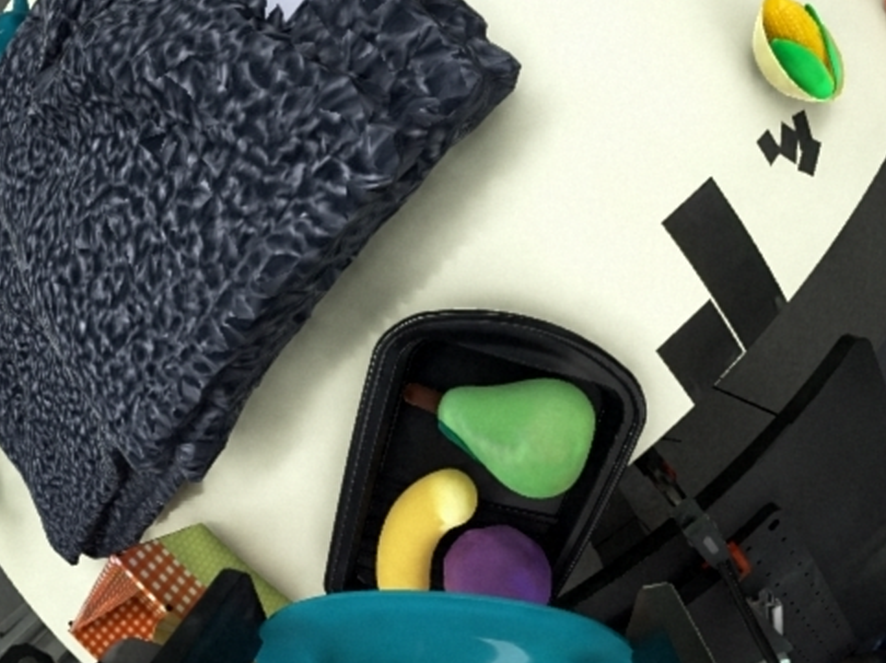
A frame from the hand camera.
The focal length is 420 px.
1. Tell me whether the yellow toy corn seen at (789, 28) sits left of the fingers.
no
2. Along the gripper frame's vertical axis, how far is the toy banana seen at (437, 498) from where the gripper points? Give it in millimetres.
down 46 millimetres
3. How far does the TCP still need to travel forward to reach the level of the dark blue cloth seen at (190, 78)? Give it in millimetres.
69 millimetres
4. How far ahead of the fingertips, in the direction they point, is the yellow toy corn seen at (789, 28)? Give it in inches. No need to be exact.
4 inches
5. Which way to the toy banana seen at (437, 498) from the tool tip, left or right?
left
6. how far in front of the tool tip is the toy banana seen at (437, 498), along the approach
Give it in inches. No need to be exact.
4 inches
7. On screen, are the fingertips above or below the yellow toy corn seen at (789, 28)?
below
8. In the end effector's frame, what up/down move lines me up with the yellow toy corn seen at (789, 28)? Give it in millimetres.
up 227 millimetres
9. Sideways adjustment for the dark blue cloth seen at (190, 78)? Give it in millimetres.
left 118 millimetres
